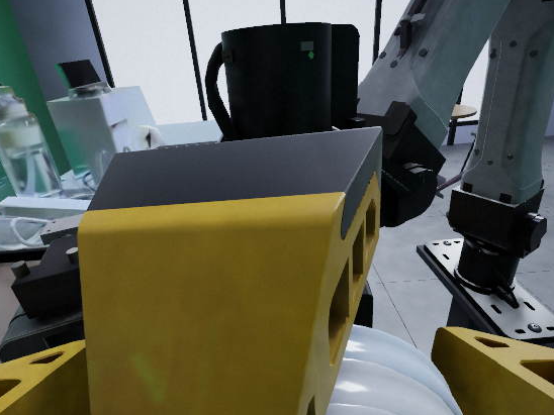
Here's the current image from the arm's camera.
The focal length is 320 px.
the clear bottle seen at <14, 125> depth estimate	0.707 m
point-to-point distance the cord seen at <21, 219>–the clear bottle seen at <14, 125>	0.272 m
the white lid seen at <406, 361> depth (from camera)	0.057 m
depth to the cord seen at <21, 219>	0.585 m
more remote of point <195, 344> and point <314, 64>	Point <314, 64>
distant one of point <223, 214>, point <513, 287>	Point <513, 287>
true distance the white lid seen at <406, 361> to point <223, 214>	0.044 m
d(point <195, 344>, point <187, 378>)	0.003 m
